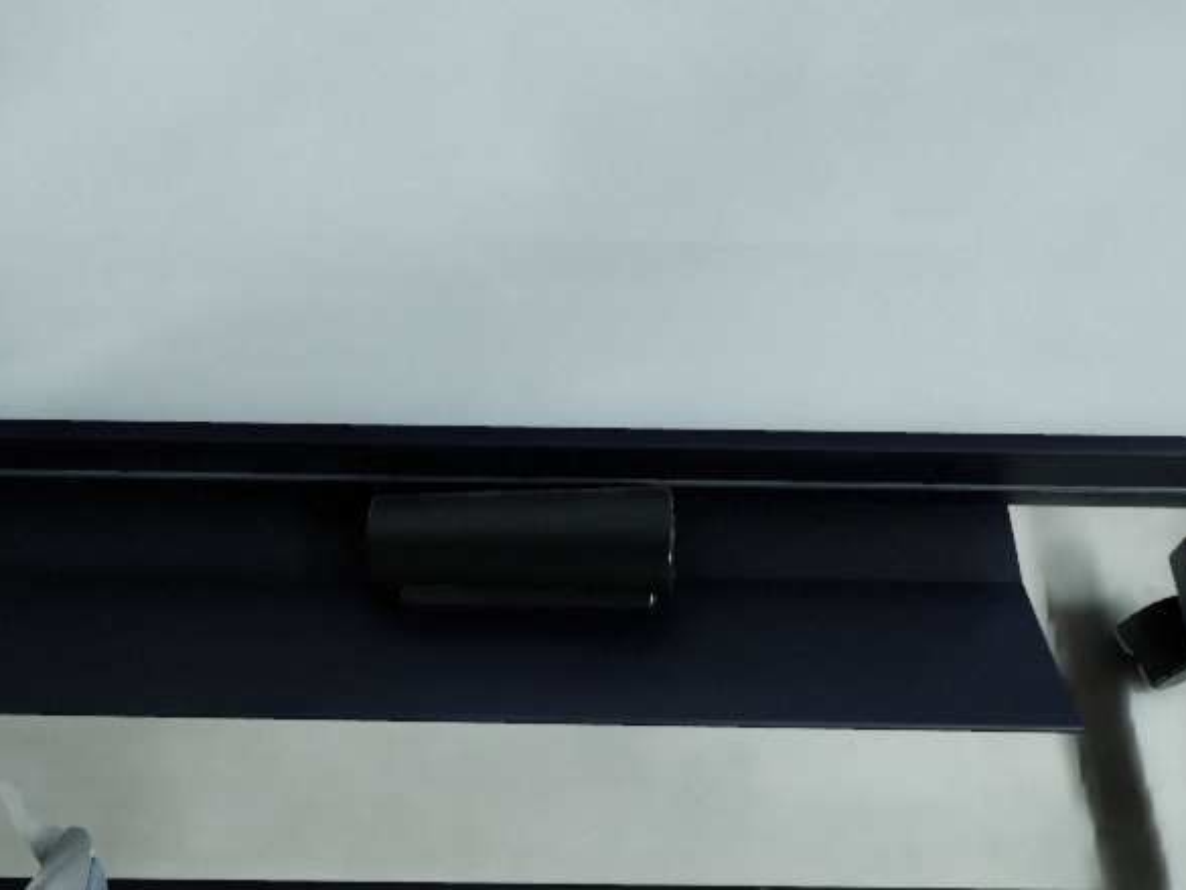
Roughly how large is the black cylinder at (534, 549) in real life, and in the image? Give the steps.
Physical size: about 3.7 cm
Edge pixels: (366, 549), (672, 549)
Size in pixels = 672 - 366 = 306 px
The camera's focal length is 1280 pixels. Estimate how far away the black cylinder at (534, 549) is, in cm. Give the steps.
Depth = focal length * physical size / size in pixels = 1280 * 3.7 / 306 = 15.5 cm
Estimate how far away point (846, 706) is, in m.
0.148
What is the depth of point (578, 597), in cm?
15.5
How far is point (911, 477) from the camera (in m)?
0.164
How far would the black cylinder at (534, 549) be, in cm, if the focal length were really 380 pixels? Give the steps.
Depth = focal length * physical size / size in pixels = 380 * 3.7 / 306 = 4.6 cm
